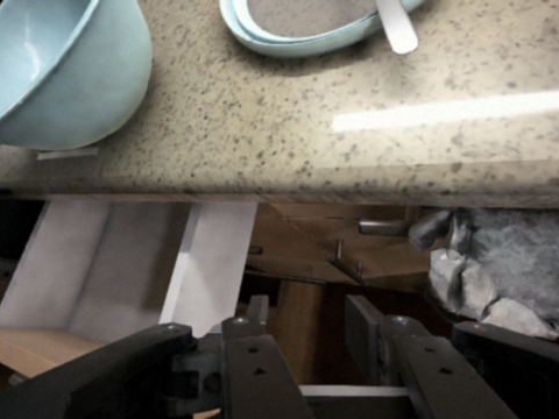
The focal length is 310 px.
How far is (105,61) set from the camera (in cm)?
20.1

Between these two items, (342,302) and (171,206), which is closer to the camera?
(171,206)

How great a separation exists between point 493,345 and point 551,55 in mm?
141

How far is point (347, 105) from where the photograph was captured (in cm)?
17.8

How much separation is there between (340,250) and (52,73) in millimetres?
342

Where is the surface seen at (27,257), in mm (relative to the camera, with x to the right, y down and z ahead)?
(-296, 57, 361)

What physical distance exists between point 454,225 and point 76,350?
35.9cm

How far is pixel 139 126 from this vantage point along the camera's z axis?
26.0 centimetres

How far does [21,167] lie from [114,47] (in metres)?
0.21

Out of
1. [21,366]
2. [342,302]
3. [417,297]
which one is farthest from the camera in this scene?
[342,302]

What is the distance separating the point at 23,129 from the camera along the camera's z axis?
200 millimetres

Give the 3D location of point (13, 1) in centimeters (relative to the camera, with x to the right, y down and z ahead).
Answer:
(-23.4, -18.3, 27.1)

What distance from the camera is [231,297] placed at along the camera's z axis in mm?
312

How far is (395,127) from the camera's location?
6.32 inches

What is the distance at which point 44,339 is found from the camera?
1.092 feet

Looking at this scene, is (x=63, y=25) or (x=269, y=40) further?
(x=63, y=25)

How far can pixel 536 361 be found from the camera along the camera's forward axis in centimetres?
6.9
